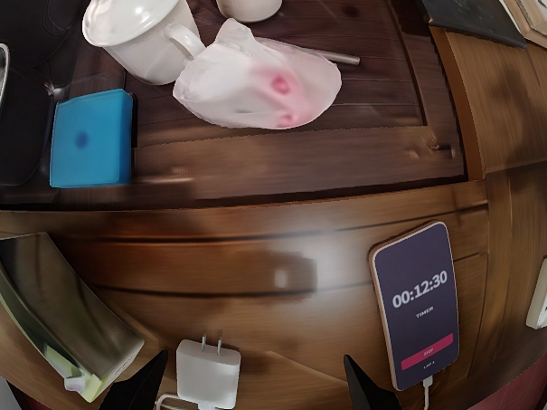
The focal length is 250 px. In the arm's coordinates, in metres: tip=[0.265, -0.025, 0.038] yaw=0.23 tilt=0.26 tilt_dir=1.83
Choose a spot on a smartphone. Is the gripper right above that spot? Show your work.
Smartphone: at (412, 311)
Spot straight below the gripper: (261, 301)
Gap right in the image ≈ 0.125 m
Gap up in the image ≈ -0.018 m
Image right, in the arm's axes = (cos(yaw), sin(yaw)) = (cos(0.23), sin(0.23)) = (0.974, 0.228)
Image up, in the arm's axes = (-sin(yaw), cos(yaw)) = (-0.228, 0.974)
Move = gap right × image right + gap up × image up = 0.125 × (0.974, 0.228) + (-0.018) × (-0.228, 0.974) = (0.126, 0.011) m
Goal = tip + move = (0.265, -0.025) + (0.126, 0.011) = (0.391, -0.014) m
Distance to move = √(0.126² + 0.011²) = 0.126 m
Lined up (within 0.02 m)? 0.126 ≥ 0.02, so no
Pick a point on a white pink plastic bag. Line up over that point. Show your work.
White pink plastic bag: at (250, 68)
Spot straight below the gripper: (261, 301)
Gap right in the image ≈ -0.004 m
Gap up in the image ≈ 0.159 m
Image right, in the arm's axes = (cos(yaw), sin(yaw)) = (cos(0.23), sin(0.23)) = (0.974, 0.228)
Image up, in the arm's axes = (-sin(yaw), cos(yaw)) = (-0.228, 0.974)
Move = gap right × image right + gap up × image up = -0.004 × (0.974, 0.228) + 0.159 × (-0.228, 0.974) = (-0.040, 0.154) m
Goal = tip + move = (0.265, -0.025) + (-0.040, 0.154) = (0.225, 0.129) m
Distance to move = √((-0.040)² + 0.154²) = 0.159 m
Lined up already (within 0.02 m)? 0.159 ≥ 0.02, so no
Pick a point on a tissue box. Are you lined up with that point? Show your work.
Tissue box: at (72, 329)
Spot straight below the gripper: (261, 301)
Gap right in the image ≈ -0.140 m
Gap up in the image ≈ -0.024 m
Image right, in the arm's axes = (cos(yaw), sin(yaw)) = (cos(0.23), sin(0.23)) = (0.974, 0.228)
Image up, in the arm's axes = (-sin(yaw), cos(yaw)) = (-0.228, 0.974)
Move = gap right × image right + gap up × image up = -0.140 × (0.974, 0.228) + (-0.024) × (-0.228, 0.974) = (-0.131, -0.055) m
Goal = tip + move = (0.265, -0.025) + (-0.131, -0.055) = (0.134, -0.080) m
Distance to move = √((-0.131)² + (-0.055)²) = 0.142 m
Lined up (within 0.02 m)? 0.142 ≥ 0.02, so no
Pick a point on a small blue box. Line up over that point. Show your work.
Small blue box: at (80, 143)
Spot straight below the gripper: (261, 301)
Gap right in the image ≈ -0.171 m
Gap up in the image ≈ 0.128 m
Image right, in the arm's axes = (cos(yaw), sin(yaw)) = (cos(0.23), sin(0.23)) = (0.974, 0.228)
Image up, in the arm's axes = (-sin(yaw), cos(yaw)) = (-0.228, 0.974)
Move = gap right × image right + gap up × image up = -0.171 × (0.974, 0.228) + 0.128 × (-0.228, 0.974) = (-0.196, 0.086) m
Goal = tip + move = (0.265, -0.025) + (-0.196, 0.086) = (0.069, 0.061) m
Distance to move = √((-0.196)² + 0.086²) = 0.214 m
Lined up already (within 0.02 m)? 0.214 ≥ 0.02, so no
